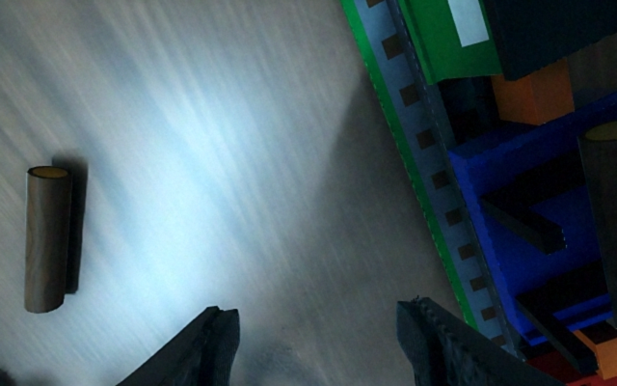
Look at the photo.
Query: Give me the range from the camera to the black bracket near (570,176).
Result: 111 mm
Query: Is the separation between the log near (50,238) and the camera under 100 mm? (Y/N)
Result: N
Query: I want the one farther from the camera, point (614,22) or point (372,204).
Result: point (372,204)
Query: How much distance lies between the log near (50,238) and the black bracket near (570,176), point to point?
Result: 239 mm
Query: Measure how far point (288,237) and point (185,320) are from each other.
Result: 90 mm
